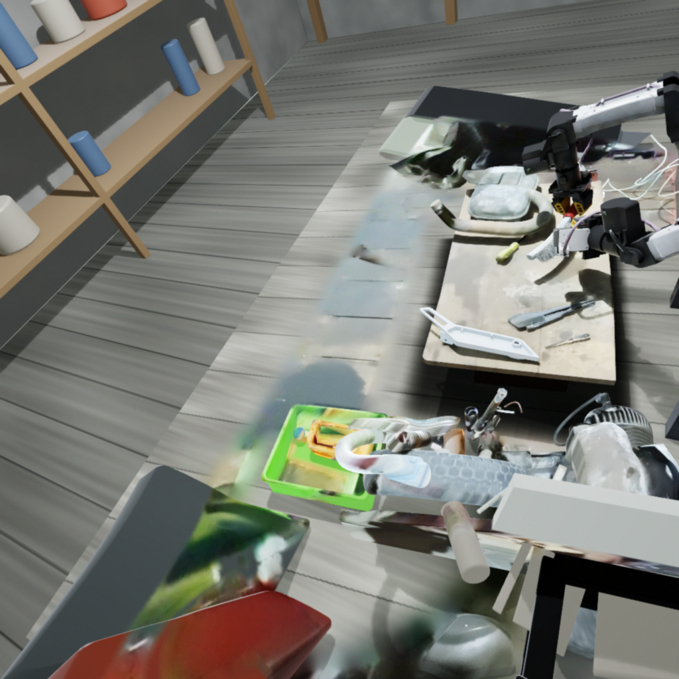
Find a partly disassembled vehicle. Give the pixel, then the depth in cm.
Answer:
(434, 480), 90.3 cm

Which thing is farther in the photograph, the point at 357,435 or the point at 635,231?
the point at 635,231

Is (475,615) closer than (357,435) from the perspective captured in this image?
No

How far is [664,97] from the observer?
971 mm

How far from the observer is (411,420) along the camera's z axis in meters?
1.122

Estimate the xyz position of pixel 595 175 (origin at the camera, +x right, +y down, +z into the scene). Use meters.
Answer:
(0.702, -0.449, 1.245)

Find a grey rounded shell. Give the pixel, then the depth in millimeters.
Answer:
[483,637], 975 millimeters

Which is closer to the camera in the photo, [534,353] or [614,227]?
[614,227]

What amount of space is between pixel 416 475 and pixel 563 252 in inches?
27.94

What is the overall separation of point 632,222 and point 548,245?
0.260 m

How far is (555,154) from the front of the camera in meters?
1.174

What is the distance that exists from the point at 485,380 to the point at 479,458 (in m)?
0.502

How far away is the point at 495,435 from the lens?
124.2 centimetres

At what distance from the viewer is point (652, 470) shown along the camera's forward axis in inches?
31.75

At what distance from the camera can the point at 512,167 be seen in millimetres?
1506

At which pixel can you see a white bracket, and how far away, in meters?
(449, 331), 1.208 meters

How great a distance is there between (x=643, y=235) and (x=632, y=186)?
3.174 ft

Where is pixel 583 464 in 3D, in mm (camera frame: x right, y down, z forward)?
(471, 242, 879)

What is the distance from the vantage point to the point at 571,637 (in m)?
0.872

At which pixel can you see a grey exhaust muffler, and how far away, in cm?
[509, 193], 142.2 cm

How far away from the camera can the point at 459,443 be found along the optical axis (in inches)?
42.66
